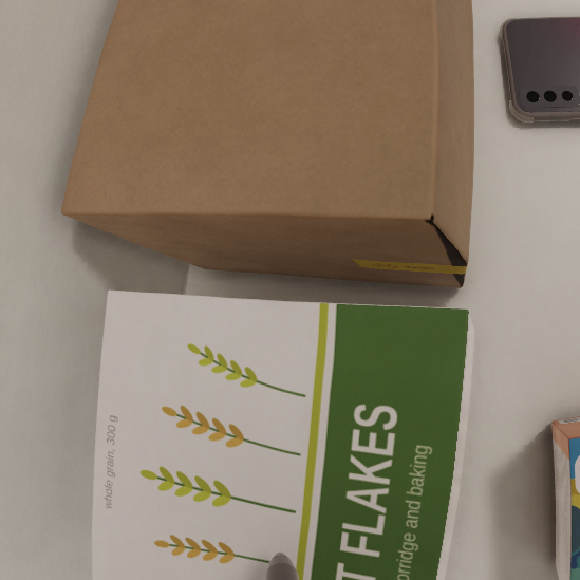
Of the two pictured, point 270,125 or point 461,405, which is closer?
point 461,405

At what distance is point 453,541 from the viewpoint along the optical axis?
28.1 centimetres

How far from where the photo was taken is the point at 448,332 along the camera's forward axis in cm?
17.4

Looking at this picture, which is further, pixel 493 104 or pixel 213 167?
pixel 493 104

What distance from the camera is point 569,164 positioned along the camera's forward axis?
283 mm

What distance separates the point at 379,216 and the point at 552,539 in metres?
0.231

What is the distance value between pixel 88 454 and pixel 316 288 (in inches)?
7.23

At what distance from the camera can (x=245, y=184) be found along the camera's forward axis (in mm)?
201

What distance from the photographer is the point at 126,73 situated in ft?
0.782

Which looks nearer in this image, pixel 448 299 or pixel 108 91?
pixel 108 91

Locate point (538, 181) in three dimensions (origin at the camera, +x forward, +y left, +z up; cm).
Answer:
(29.0, -15.5, 6.6)

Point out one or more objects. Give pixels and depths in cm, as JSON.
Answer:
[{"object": "large brown box", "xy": [353, 53], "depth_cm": 19.1}]

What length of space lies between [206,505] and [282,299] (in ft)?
0.561

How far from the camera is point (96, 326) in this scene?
0.976ft

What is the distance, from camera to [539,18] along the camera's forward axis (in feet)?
0.945

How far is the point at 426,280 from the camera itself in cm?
28.9

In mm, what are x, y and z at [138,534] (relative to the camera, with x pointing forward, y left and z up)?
(211, 68, -113)

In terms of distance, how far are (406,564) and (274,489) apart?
5.9 cm
